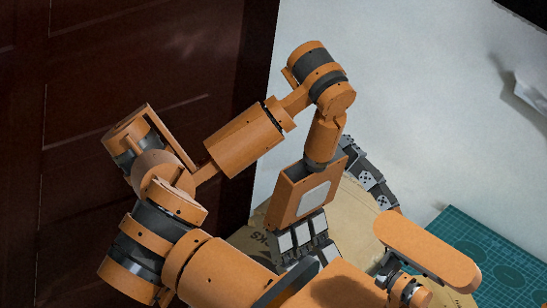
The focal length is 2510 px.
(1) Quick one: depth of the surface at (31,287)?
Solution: Looks like 4.71 m.
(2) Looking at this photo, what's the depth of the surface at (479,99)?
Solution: The camera is 4.21 m from the surface at (479,99).
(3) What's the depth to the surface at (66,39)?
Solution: Looks like 4.29 m.
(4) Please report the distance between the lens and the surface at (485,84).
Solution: Its depth is about 4.19 m.
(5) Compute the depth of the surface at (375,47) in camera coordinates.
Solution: It's 4.30 m away.
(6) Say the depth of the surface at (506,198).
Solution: The depth is 4.31 m.
